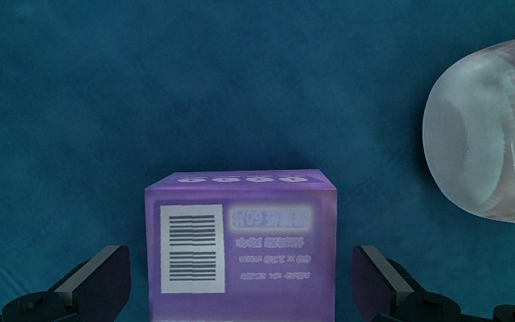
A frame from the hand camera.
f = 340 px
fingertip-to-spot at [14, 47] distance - 15 cm
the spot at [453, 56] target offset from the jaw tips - right by 10 cm, up by 9 cm and forward by 3 cm
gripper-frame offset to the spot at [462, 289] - right by 11 cm, down by 3 cm and forward by 3 cm
